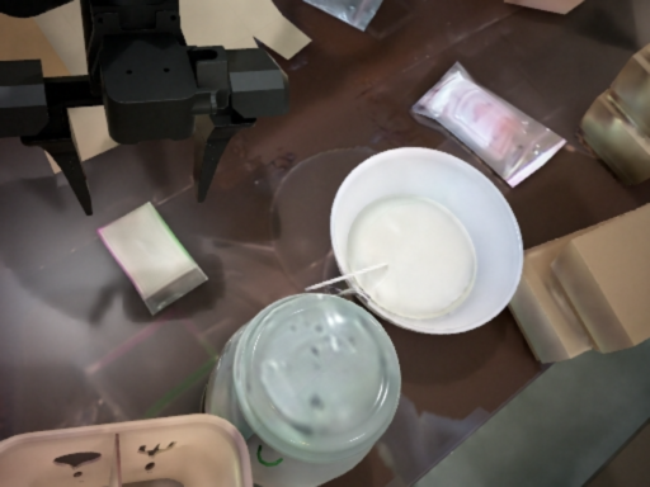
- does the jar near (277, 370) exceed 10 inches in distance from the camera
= yes
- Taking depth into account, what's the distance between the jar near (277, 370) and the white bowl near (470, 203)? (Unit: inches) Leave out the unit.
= 10.3
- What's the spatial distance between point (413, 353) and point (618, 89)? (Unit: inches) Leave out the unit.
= 11.3
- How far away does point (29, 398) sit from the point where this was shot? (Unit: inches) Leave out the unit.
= 19.2
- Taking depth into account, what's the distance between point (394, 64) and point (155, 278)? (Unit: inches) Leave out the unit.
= 11.5
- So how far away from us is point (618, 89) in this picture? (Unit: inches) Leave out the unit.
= 25.2
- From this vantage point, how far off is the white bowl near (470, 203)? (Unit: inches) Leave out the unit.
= 23.3
